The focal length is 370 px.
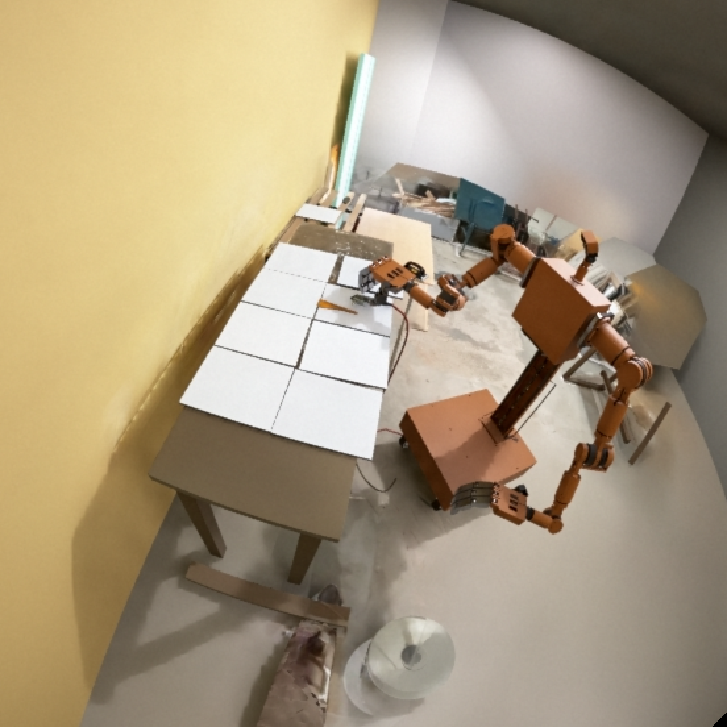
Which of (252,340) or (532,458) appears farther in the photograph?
(532,458)

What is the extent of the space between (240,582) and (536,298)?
175.0 centimetres

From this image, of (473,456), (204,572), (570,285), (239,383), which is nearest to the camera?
(239,383)

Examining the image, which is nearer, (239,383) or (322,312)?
(239,383)

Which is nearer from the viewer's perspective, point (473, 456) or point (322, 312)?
point (322, 312)

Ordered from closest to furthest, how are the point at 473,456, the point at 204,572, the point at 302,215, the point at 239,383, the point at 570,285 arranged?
the point at 239,383 < the point at 570,285 < the point at 204,572 < the point at 473,456 < the point at 302,215

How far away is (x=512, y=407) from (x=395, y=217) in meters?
1.814

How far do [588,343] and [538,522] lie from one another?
673 millimetres

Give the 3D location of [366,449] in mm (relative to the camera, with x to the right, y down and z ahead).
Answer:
(11, 243, 1019)

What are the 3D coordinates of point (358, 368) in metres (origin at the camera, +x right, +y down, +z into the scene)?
(-0.015, 0.015, 1.235)

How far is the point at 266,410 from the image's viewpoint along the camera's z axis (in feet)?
3.397

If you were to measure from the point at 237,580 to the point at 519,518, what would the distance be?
1215 mm

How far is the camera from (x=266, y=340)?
1231 millimetres

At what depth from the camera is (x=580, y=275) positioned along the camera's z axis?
1188mm

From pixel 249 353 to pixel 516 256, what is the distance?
113.5 cm

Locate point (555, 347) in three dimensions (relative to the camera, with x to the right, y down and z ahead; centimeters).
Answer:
(74.0, -5.5, 129.1)

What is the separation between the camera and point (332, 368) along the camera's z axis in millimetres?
1209

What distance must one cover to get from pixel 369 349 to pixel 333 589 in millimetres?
1093

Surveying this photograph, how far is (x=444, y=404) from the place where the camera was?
208.7 centimetres

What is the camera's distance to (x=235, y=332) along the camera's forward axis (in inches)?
48.16

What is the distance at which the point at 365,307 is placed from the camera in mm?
1479

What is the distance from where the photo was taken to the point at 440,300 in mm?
1287

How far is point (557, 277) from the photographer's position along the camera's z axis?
1.222 m
